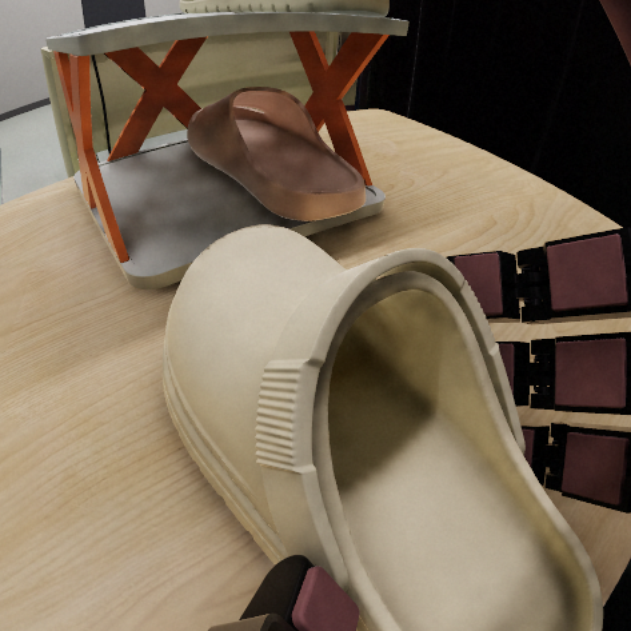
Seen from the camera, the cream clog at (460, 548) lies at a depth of thirteen centimetres.
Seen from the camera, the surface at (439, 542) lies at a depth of fourteen centimetres.
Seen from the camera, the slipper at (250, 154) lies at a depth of thirty-five centimetres.
